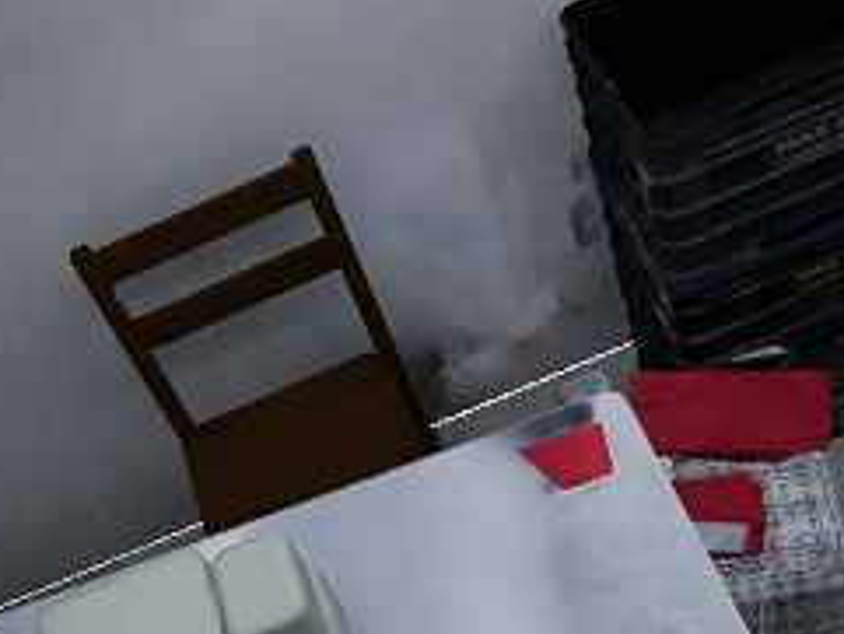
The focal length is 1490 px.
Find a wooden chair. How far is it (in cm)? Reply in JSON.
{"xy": [320, 436], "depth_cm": 254.7}
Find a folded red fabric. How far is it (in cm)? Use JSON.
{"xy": [723, 408], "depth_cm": 236.9}
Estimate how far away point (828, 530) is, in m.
2.228
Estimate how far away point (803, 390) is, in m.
2.351
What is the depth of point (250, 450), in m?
2.581
